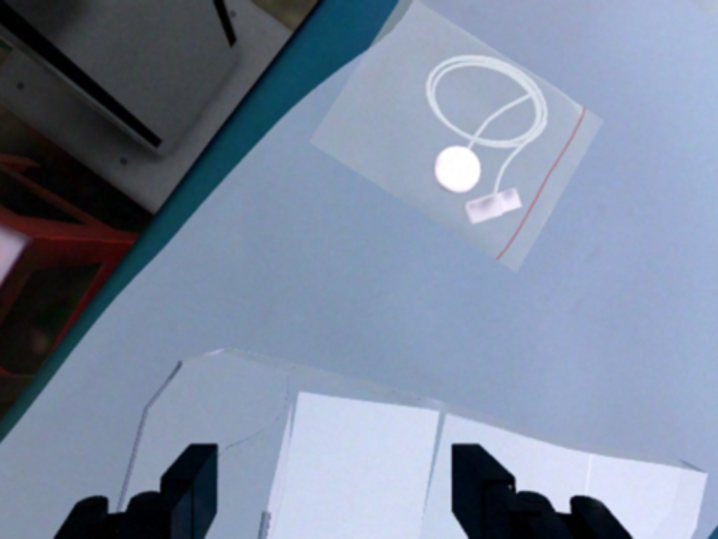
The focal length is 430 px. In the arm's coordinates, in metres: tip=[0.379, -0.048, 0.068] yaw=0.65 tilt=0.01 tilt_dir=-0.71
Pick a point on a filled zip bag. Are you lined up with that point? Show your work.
Filled zip bag: pixel (415, 126)
Spot straight below the gripper: (325, 362)
Offset right in the image ~ 0.055 m
Offset up in the image ~ 0.144 m
Image right, in the arm's axes = (cos(yaw), sin(yaw)) = (cos(0.65), sin(0.65)) = (0.796, 0.605)
Image up, in the arm's axes = (-sin(yaw), cos(yaw)) = (-0.605, 0.796)
Move = offset right * image right + offset up * image up = 0.055 * (0.796, 0.605) + 0.144 * (-0.605, 0.796) = (-0.043, 0.148) m
New position = tip + move = (0.379, -0.048) + (-0.043, 0.148) = (0.336, 0.100) m
Distance to move = sqrt((-0.043)**2 + 0.148**2) = 0.154 m
Lined up (within 0.02 m)? 0.154 >= 0.02, so no
